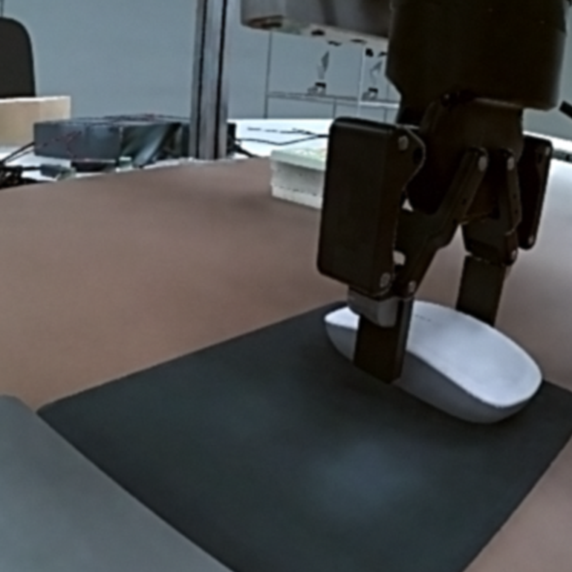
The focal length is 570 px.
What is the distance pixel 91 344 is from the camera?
274 mm

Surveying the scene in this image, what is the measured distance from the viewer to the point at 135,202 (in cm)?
57.0

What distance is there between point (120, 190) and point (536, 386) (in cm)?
51.9

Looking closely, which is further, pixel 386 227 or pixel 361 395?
pixel 361 395

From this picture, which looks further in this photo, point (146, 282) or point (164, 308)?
point (146, 282)

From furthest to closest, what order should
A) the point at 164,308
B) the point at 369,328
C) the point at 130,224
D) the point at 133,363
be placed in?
the point at 130,224 → the point at 164,308 → the point at 133,363 → the point at 369,328

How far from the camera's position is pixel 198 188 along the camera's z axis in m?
0.65

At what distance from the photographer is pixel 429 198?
21.5 cm

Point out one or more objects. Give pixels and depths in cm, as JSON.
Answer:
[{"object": "white computer mouse", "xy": [481, 367], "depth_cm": 23.0}]

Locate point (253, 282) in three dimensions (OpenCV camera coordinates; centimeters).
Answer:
(-2.2, -0.3, 37.3)

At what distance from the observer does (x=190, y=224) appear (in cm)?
50.1

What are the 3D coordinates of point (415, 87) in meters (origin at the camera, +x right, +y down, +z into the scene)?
(0.048, -0.074, 0.199)

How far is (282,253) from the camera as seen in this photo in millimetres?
437

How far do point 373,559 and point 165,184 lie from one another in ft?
1.90

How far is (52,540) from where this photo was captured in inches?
5.31

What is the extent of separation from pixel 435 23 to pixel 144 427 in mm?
187

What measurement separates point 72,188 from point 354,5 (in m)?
0.47

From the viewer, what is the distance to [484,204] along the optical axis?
234mm
